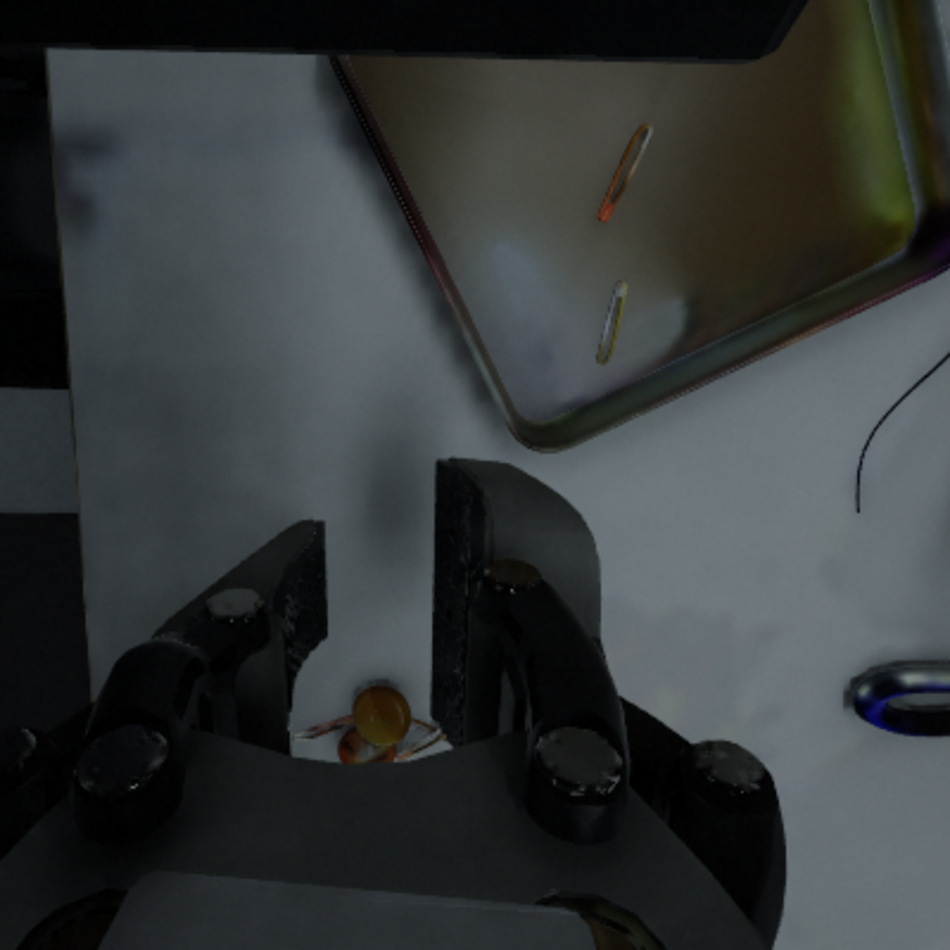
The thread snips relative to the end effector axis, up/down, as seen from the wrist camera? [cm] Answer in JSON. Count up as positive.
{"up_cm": -6.9}
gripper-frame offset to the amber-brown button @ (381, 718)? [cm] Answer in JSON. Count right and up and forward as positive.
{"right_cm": -0.2, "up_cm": -8.3, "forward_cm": 3.2}
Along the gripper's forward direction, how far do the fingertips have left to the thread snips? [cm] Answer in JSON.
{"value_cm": 3.4}
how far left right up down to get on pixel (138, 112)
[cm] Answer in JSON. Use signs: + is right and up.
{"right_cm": -5.8, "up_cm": 8.9}
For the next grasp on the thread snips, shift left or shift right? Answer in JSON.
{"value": "right"}
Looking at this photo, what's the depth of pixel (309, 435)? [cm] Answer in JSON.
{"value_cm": 18.7}
